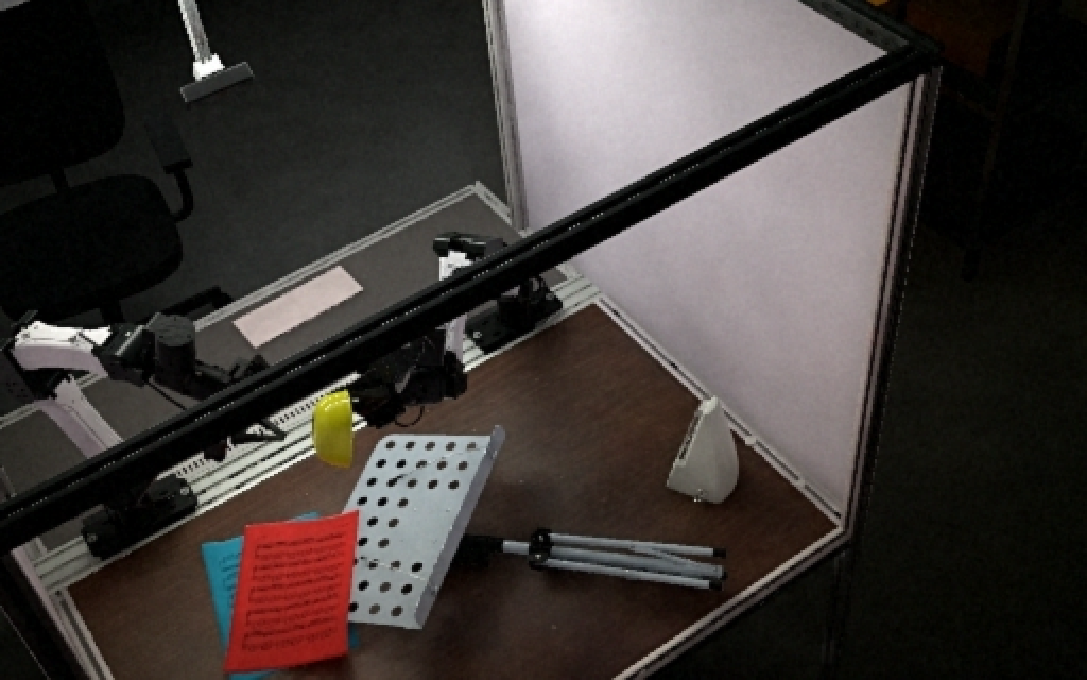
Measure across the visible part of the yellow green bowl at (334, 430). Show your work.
Real size ≈ 10.5 cm
Opposite edges: (332, 393), (332, 465)
Size in the image = 465 − 393 = 72 px
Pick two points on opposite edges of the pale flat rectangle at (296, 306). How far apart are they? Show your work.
Real size ≈ 25.9 cm
Opposite edges: (243, 335), (352, 278)
Size in the image = √((352 − 243)² + (335 − 278)²) = 123 px
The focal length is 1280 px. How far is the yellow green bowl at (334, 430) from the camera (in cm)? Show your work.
Depth = focal length × real size ÷ size in the image = 1280 × 10.5 ÷ 72 = 186.7 cm
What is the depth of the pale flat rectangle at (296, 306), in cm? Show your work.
Depth = focal length × real size ÷ size in the image = 1280 × 25.9 ÷ 123 = 269.5 cm
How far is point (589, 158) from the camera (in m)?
2.41
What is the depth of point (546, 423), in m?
2.40
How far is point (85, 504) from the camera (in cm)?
113.5
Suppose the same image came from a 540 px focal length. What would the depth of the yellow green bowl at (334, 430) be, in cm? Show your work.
Depth = focal length × real size ÷ size in the image = 540 × 10.5 ÷ 72 = 78.8 cm
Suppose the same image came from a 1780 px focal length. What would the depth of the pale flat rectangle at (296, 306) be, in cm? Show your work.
Depth = focal length × real size ÷ size in the image = 1780 × 25.9 ÷ 123 = 374.8 cm
